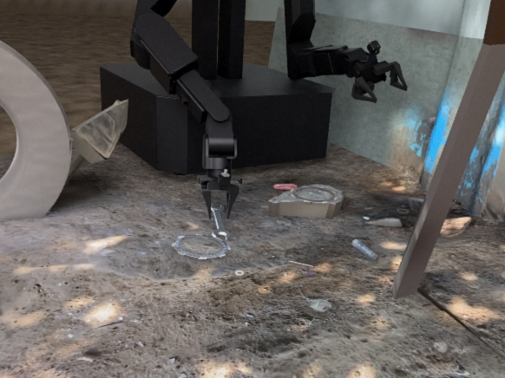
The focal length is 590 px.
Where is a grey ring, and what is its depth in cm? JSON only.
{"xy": [225, 247], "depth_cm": 127.2}
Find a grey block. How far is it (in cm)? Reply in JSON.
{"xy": [94, 149], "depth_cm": 140.2}
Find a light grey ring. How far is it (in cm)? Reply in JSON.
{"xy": [40, 118], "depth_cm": 121.8}
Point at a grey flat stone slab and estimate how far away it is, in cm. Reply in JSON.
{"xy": [292, 205], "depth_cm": 148.5}
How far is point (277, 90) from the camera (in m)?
1.766
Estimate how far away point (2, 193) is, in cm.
127.2
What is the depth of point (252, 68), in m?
2.135
